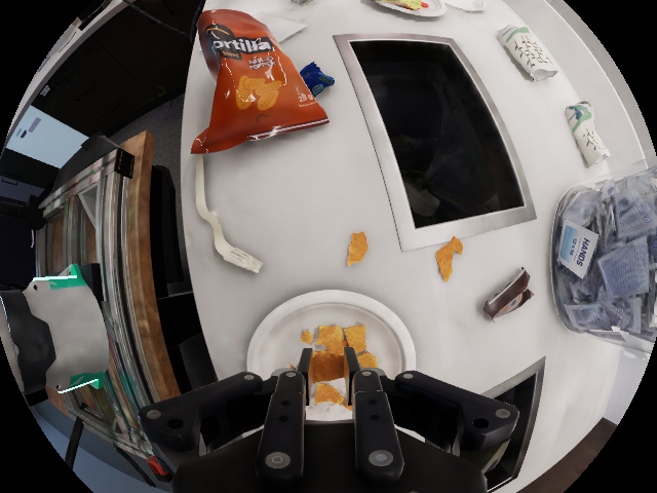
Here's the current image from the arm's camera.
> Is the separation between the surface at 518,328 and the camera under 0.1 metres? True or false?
False.
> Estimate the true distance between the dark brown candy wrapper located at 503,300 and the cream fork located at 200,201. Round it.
0.31 metres.
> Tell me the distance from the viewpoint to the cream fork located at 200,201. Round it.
0.20 metres.
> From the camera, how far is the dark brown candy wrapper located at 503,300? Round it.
0.18 metres.
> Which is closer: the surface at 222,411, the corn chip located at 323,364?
The surface at 222,411.
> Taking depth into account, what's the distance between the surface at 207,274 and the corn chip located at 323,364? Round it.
0.14 metres.
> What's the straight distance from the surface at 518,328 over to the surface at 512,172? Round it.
0.18 metres.
